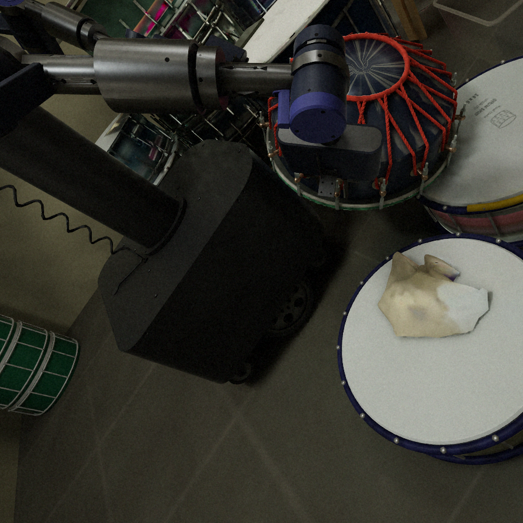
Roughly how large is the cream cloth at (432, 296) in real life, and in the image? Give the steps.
True size: about 18.9 cm
Endpoints: (383, 293), (487, 301)
Apparent size = sqrt((487 - 383)^2 + (301 - 293)^2) = 104 px
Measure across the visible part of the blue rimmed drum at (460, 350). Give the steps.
True size: about 39.4 cm
Endpoints: (438, 459), (484, 235)
Apparent size = sqrt((484 - 438)^2 + (459 - 235)^2) = 229 px
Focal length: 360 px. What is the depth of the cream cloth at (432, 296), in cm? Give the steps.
Depth = focal length * true size / apparent size = 360 * 18.9 / 104 = 65.4 cm
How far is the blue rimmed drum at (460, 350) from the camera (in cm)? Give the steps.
Depth = focal length * true size / apparent size = 360 * 39.4 / 229 = 61.9 cm
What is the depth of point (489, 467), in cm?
63.1
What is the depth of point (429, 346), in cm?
63.9
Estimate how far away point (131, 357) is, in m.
1.70
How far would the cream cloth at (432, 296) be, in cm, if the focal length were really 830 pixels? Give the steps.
Depth = focal length * true size / apparent size = 830 * 18.9 / 104 = 150.8 cm
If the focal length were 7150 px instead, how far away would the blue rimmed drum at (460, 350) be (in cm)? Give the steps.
Depth = focal length * true size / apparent size = 7150 * 39.4 / 229 = 1230.2 cm
